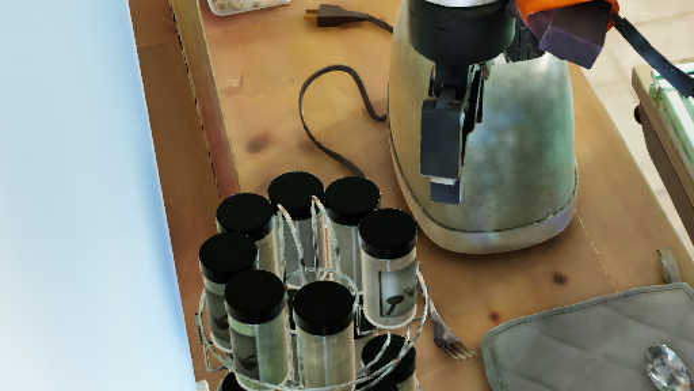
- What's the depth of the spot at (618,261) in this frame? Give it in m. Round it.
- The spot at (618,261) appears at a camera distance of 1.4 m.
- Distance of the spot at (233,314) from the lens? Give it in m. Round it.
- The camera is separated from the spot at (233,314) by 1.1 m.
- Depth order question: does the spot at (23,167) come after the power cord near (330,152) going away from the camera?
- no
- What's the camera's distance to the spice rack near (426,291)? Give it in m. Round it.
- The picture puts the spice rack near (426,291) at a depth of 1.2 m.
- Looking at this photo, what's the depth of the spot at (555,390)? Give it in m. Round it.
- The distance between the lens and the spot at (555,390) is 1.3 m.
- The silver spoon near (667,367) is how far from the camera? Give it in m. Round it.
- The silver spoon near (667,367) lies at roughly 1.3 m from the camera.
